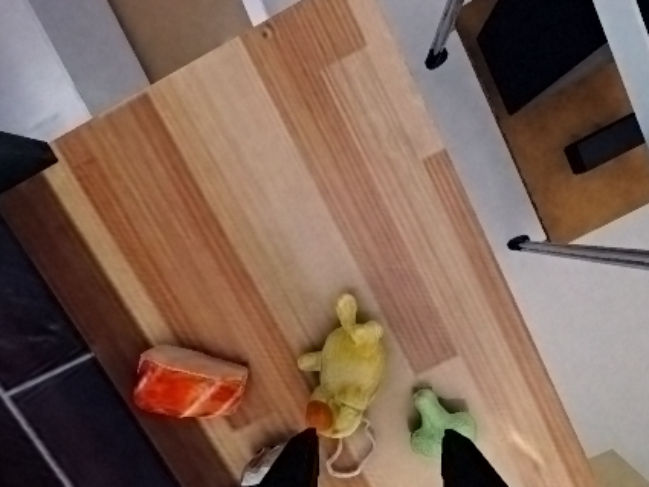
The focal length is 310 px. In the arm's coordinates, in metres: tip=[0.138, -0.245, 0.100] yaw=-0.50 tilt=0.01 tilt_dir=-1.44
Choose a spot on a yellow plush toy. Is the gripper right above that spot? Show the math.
Yellow plush toy: at (358, 371)
Where the gripper would land: (375, 376)
Offset right in the image ≈ -0.010 m
Offset up in the image ≈ 0.020 m
Image right, in the arm's axes = (cos(yaw), sin(yaw)) = (cos(-0.50), sin(-0.50)) = (0.878, -0.479)
Image up, in the arm's axes = (-sin(yaw), cos(yaw)) = (0.479, 0.878)
Move = offset right · image right + offset up · image up = -0.010 · (0.878, -0.479) + 0.020 · (0.479, 0.878) = (0.001, 0.022) m
Target = tip + move = (0.138, -0.245) + (0.001, 0.022) = (0.139, -0.223) m
Length of the move = √(0.001² + 0.022²) = 0.022 m
Lined up (within 0.02 m)? 0.022 ≥ 0.02, so no
